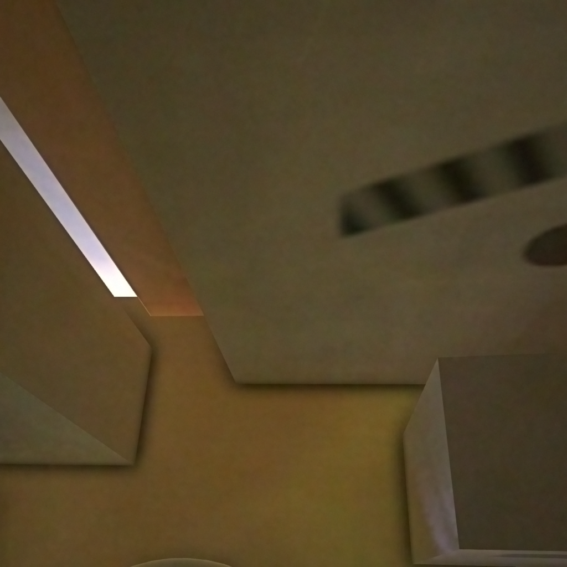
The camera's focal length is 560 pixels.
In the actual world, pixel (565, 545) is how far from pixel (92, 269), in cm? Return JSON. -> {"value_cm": 15.4}
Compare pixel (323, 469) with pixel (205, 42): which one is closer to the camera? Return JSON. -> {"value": "pixel (205, 42)"}
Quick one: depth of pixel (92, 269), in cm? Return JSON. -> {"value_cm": 18.6}
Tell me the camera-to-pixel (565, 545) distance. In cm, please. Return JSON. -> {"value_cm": 12.0}
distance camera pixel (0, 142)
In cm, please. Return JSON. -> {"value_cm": 13.6}
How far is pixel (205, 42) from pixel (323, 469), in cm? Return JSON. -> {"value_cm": 17.2}
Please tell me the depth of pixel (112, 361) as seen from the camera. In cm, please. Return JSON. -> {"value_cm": 20.2}
